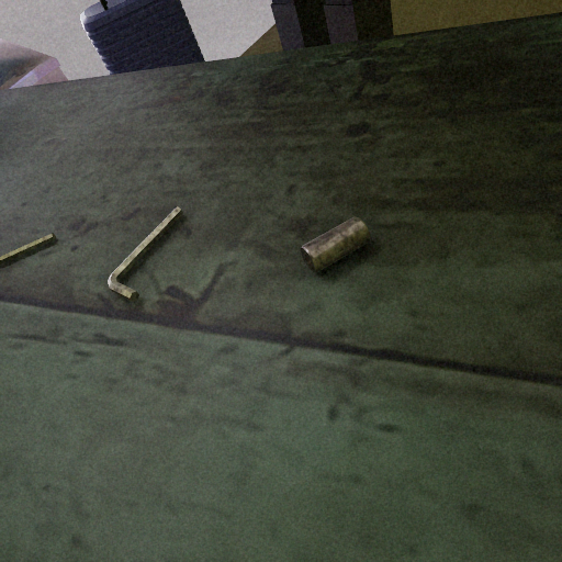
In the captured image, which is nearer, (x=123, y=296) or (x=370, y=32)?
(x=123, y=296)

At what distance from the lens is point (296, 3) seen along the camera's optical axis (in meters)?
0.60

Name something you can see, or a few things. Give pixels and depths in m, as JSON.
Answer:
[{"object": "hex key", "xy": [161, 227], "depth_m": 0.242}]

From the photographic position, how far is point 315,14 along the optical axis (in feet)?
2.08

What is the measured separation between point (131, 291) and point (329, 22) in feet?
1.69

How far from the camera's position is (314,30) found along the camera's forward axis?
0.64 meters

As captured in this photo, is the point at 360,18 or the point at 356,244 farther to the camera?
the point at 360,18

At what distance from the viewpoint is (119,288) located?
0.721 ft

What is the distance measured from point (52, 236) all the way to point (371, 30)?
50.1 centimetres

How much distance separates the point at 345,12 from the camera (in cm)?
56.0

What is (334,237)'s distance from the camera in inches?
7.53

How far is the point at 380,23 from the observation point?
0.59 meters

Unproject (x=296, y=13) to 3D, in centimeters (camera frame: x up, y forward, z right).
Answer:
(35.5, 61.0, 2.1)

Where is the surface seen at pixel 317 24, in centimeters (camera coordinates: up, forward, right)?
(36.0, 64.4, 5.2)

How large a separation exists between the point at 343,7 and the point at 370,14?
0.04 metres

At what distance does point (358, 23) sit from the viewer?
565mm

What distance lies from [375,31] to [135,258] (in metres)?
0.52
